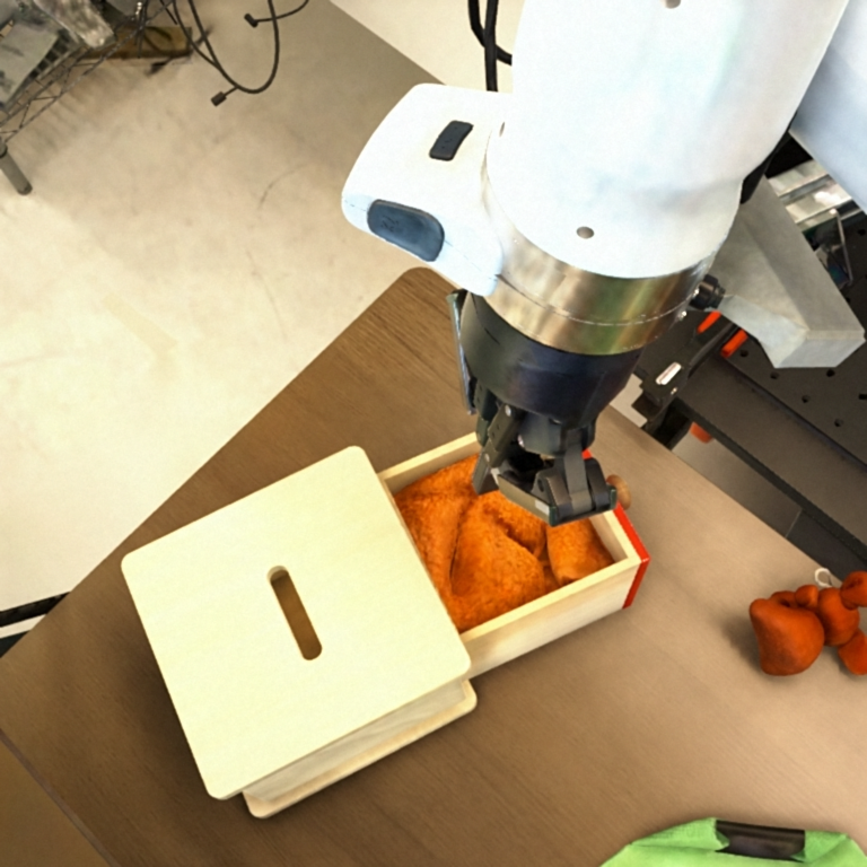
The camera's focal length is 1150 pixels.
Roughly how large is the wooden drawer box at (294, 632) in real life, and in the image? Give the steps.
Real size ≈ 18.0 cm
Opposite edges: (231, 503), (360, 768)
Size in the image = sqrt((360 - 231)^2 + (768 - 503)^2) = 295 px
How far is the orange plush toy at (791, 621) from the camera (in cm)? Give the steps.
Real size ≈ 6.5 cm
Opposite edges: (752, 622), (858, 621)
Size in the image = sqrt((858 - 752)^2 + (622 - 621)^2) = 106 px
Distance = focal length * real size / size in the image = 1150 * 6.5 / 106 = 70.5 cm
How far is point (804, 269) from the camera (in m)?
0.445
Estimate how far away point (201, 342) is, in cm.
165.6
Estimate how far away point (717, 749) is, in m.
0.680
